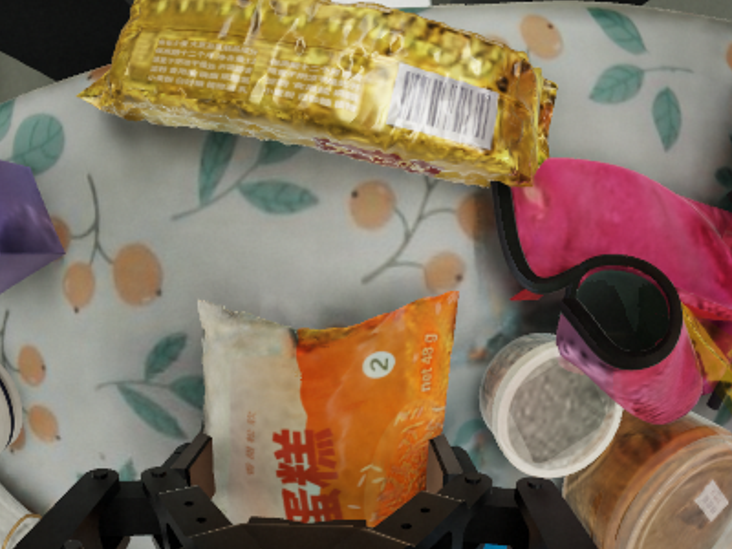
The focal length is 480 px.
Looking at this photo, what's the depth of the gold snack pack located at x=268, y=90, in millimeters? 152 mm
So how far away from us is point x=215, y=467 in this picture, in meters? 0.163 m
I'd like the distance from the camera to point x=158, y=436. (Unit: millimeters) 208 mm
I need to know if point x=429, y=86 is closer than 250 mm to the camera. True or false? True
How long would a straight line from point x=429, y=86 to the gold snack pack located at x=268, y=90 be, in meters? 0.054 m
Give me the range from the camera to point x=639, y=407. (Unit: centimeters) 16.1 cm
